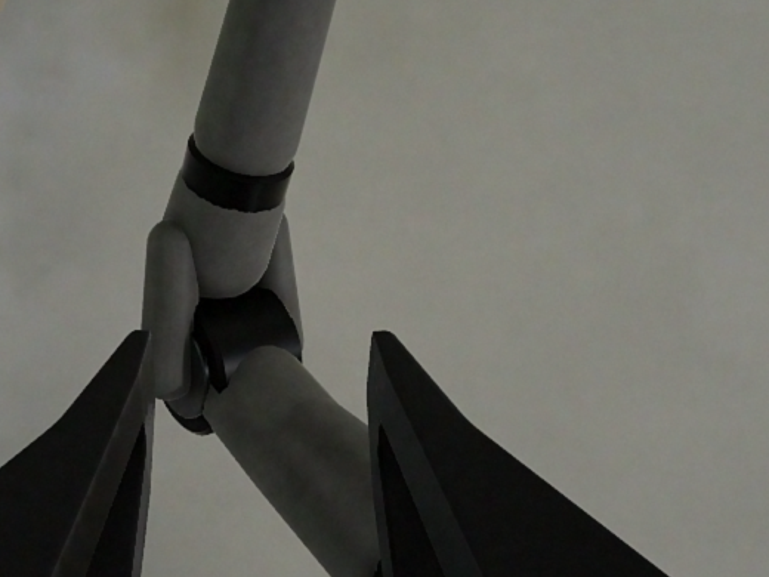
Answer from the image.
**Sideways adjustment for the point at 332,406? Round it.**
4 centimeters to the right

**What is the distance that the fingertips are from the point at 178,321? Round it.**
42 centimeters

**distance from camera to the point at 332,406? Round it.**
55 centimeters

